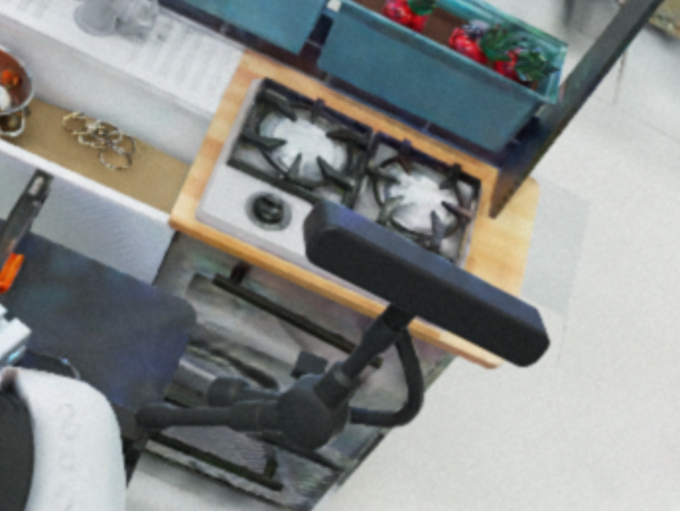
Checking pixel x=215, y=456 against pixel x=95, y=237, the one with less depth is pixel x=95, y=237.
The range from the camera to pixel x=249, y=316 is 1.42 m.
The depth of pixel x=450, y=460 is 1.93 m.
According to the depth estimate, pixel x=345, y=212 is 0.73 m from the camera.
